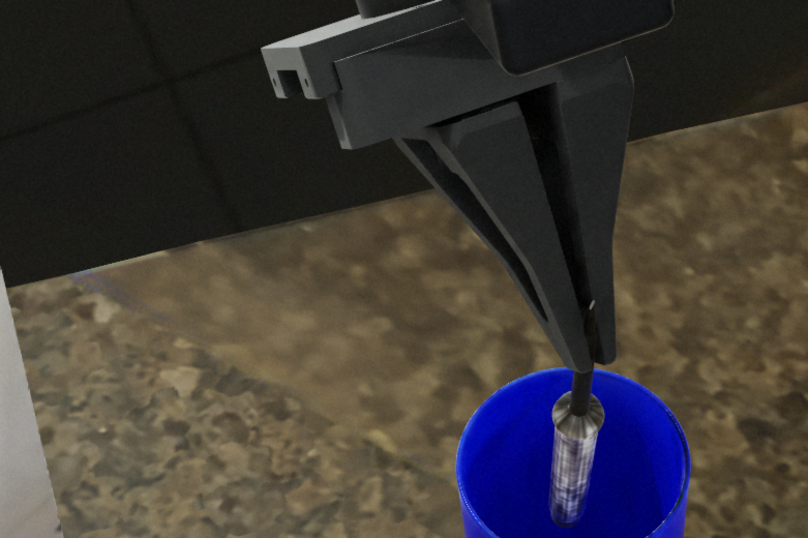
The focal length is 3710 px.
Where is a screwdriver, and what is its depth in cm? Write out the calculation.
Pixel: (588, 418)
Edges: (552, 412), (603, 415)
Size in the image = √((603 - 552)² + (415 - 412)²) = 51 px
Real size ≈ 1.4 cm
Distance from the camera = focal length · real size / size in the image = 3710 · 1.4 / 51 = 101.8 cm
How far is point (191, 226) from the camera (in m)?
2.377
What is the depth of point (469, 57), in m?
0.897
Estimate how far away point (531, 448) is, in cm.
106.1
